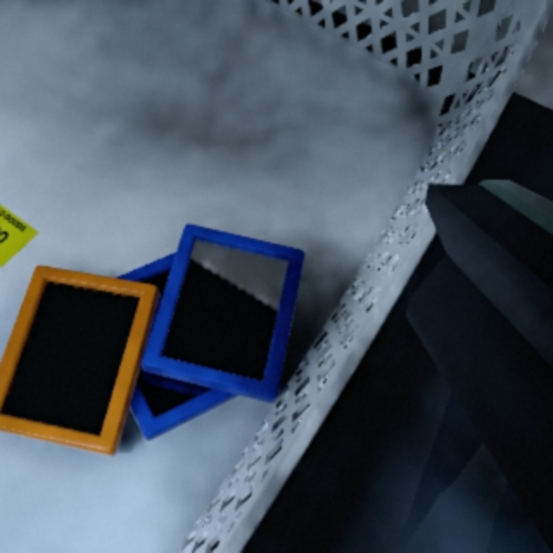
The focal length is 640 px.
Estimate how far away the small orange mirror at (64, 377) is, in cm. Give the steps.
Actual size ≈ 5.2 cm
Endpoints: (46, 442), (93, 274)
Apparent size = √((93 − 46)² + (442 − 274)²) = 174 px
Distance from the camera = focal length × actual size ÷ apparent size = 640 × 5.2 ÷ 174 = 19.1 cm
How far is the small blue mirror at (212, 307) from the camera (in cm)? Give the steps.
Actual size ≈ 4.1 cm
Endpoints: (162, 295), (290, 327)
Apparent size = √((290 − 162)² + (327 − 295)²) = 132 px
Distance from the camera = focal length × actual size ÷ apparent size = 640 × 4.1 ÷ 132 = 19.9 cm
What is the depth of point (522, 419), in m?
0.066
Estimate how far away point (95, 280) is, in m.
0.201
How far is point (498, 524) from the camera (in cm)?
18.8
